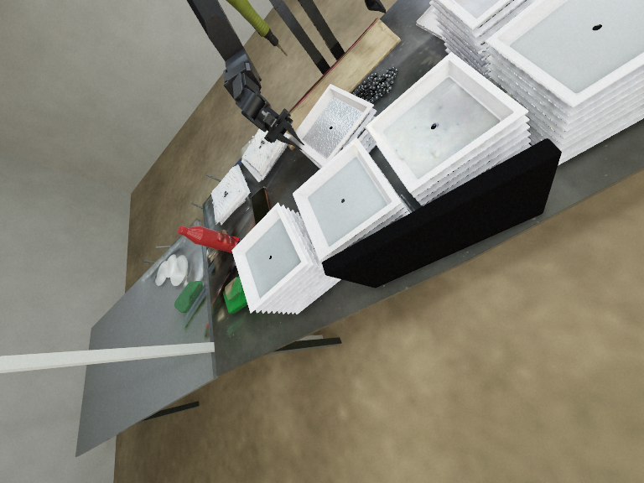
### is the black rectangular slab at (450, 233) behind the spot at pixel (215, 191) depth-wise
No.

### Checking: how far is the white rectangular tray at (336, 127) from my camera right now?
It's roughly 73.4 cm from the lens.

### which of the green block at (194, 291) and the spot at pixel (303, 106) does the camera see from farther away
It's the green block at (194, 291).

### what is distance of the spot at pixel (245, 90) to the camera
I'd say 75.5 cm.

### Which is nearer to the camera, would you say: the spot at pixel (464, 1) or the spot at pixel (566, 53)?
The spot at pixel (566, 53) is closer to the camera.

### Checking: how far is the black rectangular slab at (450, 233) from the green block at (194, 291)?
They're about 111.5 cm apart.

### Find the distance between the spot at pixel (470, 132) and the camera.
Close to 44.1 cm.

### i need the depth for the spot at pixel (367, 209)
About 52.2 cm from the camera.

